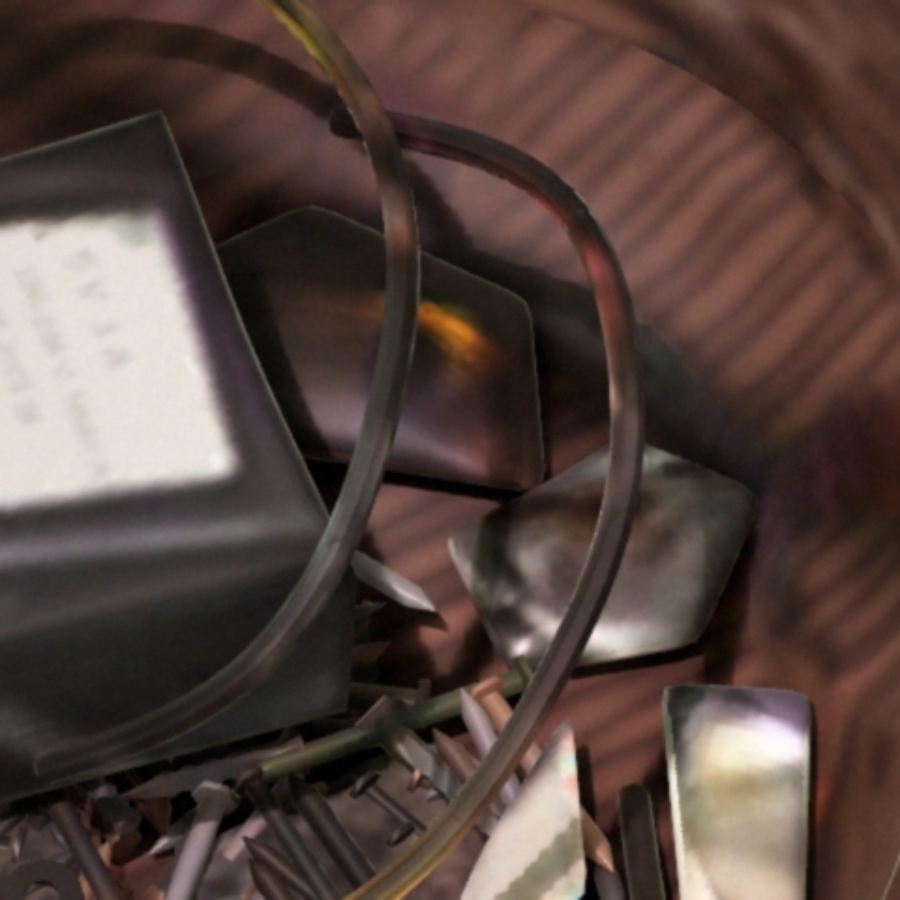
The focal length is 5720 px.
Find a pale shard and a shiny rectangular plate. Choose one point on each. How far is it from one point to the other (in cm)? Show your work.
Pale shard: at (535, 867), depth ≈ 55.9 cm
Shiny rectangular plate: at (720, 747), depth ≈ 56.9 cm
Difference across the image ≈ 2.2 cm
Depth difference = 56.9 − 55.9 = 1.0 cm
Total distance = √(difference across the image² + depth difference²) = √(2.2² + 1.0²) = 2.4 cm
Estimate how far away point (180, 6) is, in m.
0.61
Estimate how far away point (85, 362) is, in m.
0.56
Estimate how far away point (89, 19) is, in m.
0.61
